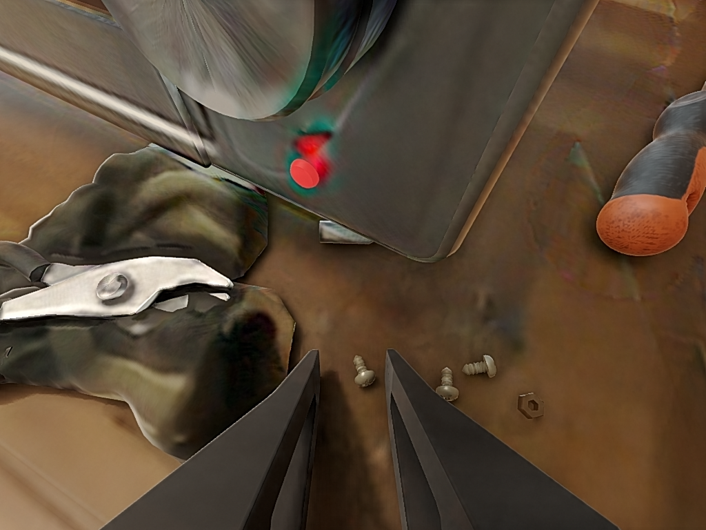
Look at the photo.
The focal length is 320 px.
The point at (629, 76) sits 25.1 cm from the gripper's fingertips.
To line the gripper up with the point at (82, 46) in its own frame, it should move 8.4 cm to the left and 10.0 cm up.
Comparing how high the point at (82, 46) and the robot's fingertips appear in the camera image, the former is higher.
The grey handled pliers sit 8.9 cm from the gripper's fingertips.
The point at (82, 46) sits 13.4 cm from the gripper's fingertips.
